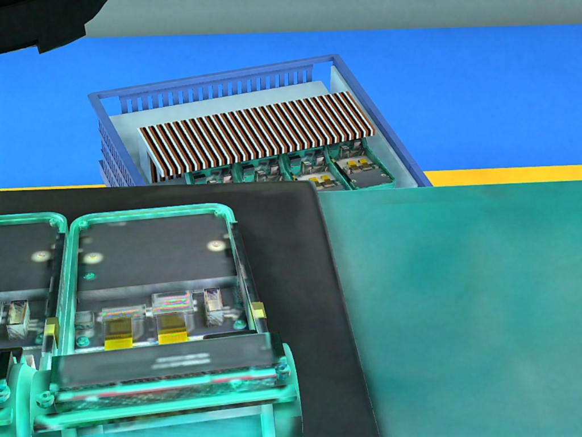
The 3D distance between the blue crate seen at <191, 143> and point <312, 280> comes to 101.7 centimeters.
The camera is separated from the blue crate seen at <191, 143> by 138.3 centimeters.
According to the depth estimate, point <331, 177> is 141.9 centimeters from the camera.
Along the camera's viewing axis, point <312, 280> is 39.0 centimeters out.
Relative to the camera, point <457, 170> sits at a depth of 204.8 centimeters.
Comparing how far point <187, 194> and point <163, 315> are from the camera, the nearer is point <163, 315>.
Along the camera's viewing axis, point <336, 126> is 143.4 centimeters out.
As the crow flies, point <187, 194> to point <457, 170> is 166.2 centimeters.
